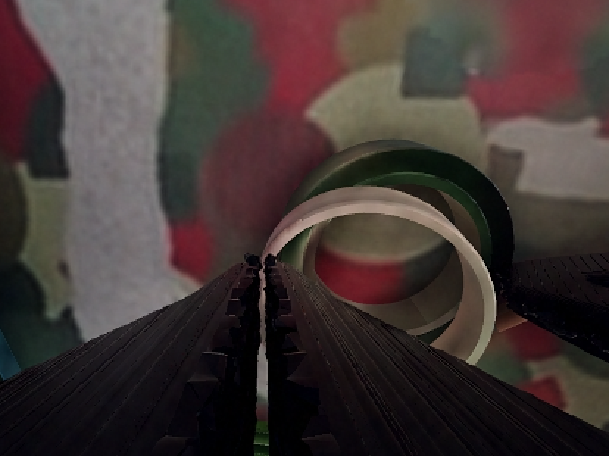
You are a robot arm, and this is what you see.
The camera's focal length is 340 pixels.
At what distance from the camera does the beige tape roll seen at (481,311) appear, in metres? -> 0.075 m
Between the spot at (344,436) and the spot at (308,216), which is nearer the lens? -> the spot at (344,436)
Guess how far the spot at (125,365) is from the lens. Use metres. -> 0.026 m
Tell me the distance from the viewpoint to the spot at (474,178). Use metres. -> 0.088 m
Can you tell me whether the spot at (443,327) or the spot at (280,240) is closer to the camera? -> the spot at (280,240)
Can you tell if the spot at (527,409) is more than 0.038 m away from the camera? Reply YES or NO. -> NO
